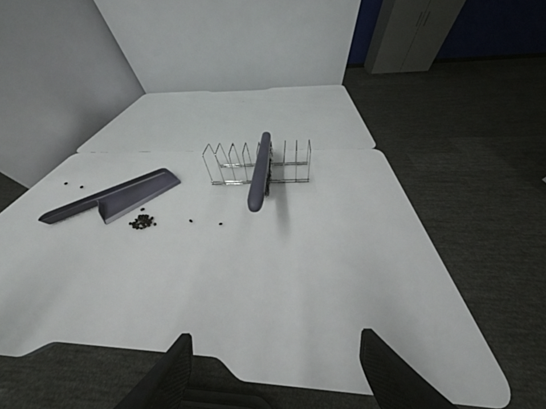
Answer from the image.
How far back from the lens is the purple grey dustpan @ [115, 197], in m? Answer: Roughly 0.526 m.
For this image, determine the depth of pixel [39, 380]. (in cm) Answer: That's 84.9 cm.
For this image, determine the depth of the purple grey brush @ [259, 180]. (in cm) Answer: The camera is 33.6 cm from the purple grey brush @ [259, 180].
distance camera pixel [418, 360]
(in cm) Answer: Its depth is about 29.0 cm.
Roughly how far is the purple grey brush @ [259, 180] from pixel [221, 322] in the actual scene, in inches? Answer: Around 10.9 in, point to point.
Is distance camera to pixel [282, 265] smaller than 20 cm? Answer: nope
